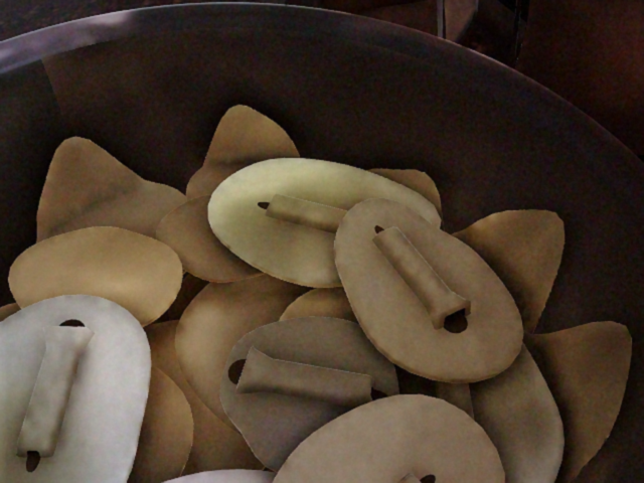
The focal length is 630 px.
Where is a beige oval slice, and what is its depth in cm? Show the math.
Position in the image: (405, 305)
Edge pixels: (334, 240), (514, 359)
Apparent span = √((514 - 334)² + (359 - 240)²) = 216 px
Actual span ≈ 7.2 cm
Depth = focal length × actual span / apparent span = 630 × 7.2 / 216 = 21.0 cm
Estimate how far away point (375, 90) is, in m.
0.254
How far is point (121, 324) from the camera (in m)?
0.211
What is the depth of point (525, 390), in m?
0.203
